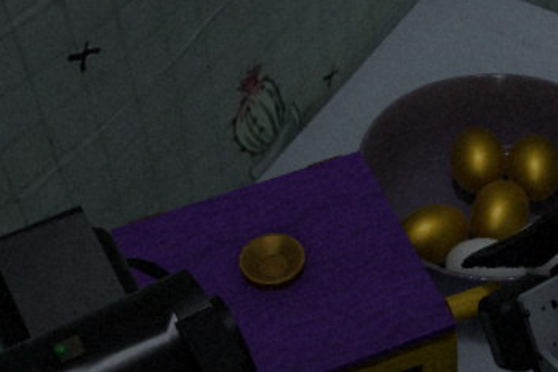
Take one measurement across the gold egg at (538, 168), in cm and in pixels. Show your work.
Real span ≈ 4.9 cm
Edge pixels: (513, 143), (557, 188)
Span in pixels = √((557 − 513)² + (188 − 143)²) = 63 px
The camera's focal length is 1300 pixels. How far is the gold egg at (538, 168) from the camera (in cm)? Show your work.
Depth = focal length × real span ÷ span in pixels = 1300 × 4.9 ÷ 63 = 101.1 cm
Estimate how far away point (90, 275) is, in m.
0.473
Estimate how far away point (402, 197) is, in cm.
102.4
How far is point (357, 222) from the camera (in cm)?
81.5
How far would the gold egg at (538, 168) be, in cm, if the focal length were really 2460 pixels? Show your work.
Depth = focal length × real span ÷ span in pixels = 2460 × 4.9 ÷ 63 = 191.3 cm
